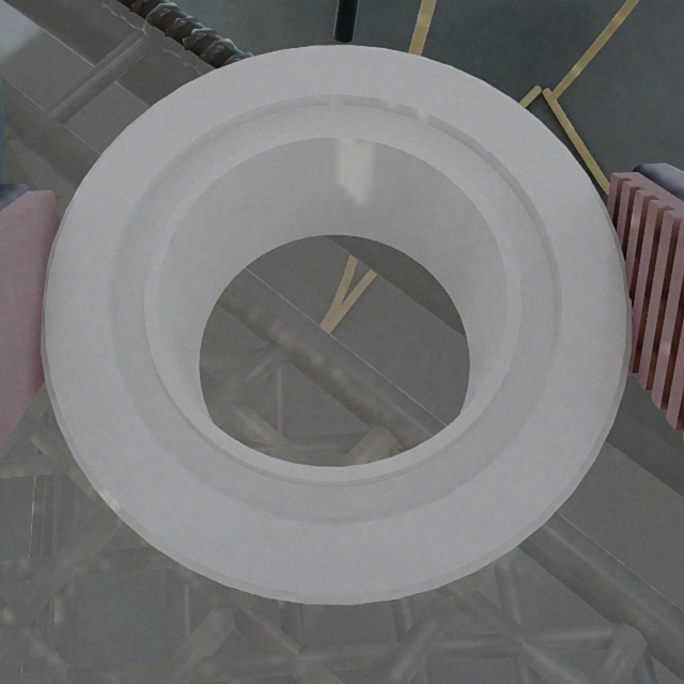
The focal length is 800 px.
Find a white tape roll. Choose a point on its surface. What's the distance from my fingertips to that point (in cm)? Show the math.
Where the fingertips would meet: at (329, 238), depth ≈ 10.7 cm
White tape roll: at (126, 261), depth ≈ 9.5 cm
Forward = object depth - fingertip depth = 9.5 - 10.7 = -1.2 cm
Right of the fingertips ≈ -2.5 cm
Down from the fingertips ≈ 0.4 cm
Distance = sqrt(forward^2 + right^2 + down^2) = sqrt((-1.2)^2 + (-2.5)^2 + 0.4^2) = 2.8 cm
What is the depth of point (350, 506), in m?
0.09
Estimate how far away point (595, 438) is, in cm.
8.5
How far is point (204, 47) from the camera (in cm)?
26.5
